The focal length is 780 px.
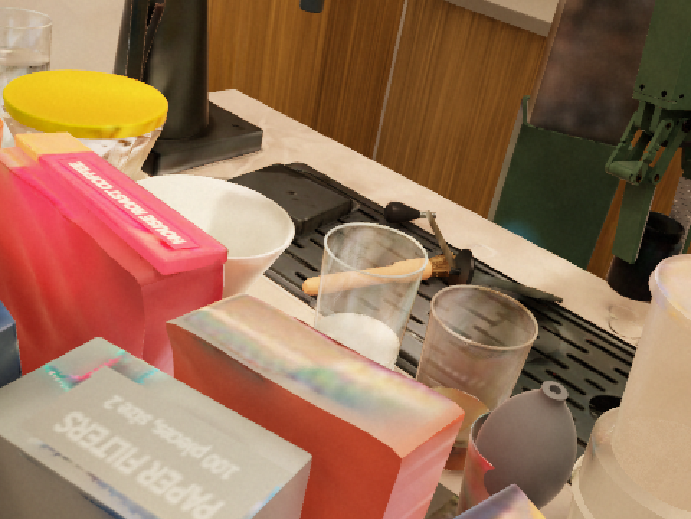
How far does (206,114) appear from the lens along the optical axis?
84.2cm

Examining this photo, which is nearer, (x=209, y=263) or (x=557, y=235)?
(x=209, y=263)

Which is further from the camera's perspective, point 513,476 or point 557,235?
point 557,235

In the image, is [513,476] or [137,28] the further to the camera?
[137,28]

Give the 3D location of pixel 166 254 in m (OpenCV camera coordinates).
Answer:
(-0.073, -0.002, 0.321)

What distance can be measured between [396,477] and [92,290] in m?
0.163

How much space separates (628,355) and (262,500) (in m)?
0.483

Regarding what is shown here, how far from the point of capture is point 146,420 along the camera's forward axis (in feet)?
0.917

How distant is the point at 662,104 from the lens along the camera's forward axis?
599 mm

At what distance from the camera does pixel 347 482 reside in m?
0.289

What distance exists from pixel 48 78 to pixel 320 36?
150.4cm

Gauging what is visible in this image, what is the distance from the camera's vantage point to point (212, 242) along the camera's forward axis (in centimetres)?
34.5

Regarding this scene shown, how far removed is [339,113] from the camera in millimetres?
2172

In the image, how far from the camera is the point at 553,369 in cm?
62.2

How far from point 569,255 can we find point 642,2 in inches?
13.46

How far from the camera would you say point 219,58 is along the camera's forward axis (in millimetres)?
1763

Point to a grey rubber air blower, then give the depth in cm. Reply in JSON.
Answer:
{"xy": [520, 430], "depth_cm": 37.0}

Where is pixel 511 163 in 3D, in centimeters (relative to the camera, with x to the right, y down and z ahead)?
(22.3, -12.8, 104.6)
